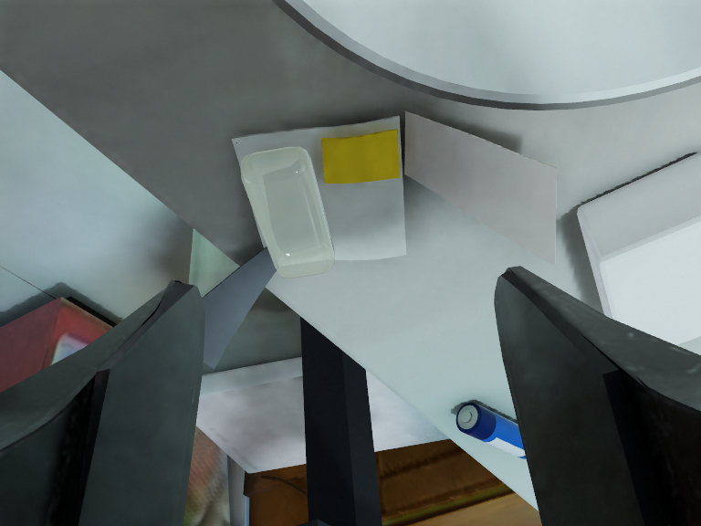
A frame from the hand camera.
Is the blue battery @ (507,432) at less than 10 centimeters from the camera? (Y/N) N
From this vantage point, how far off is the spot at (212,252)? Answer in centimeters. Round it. The camera is 86 centimeters from the spot at (212,252).
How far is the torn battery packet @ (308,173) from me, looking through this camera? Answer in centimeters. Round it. Roughly 18 centimeters.
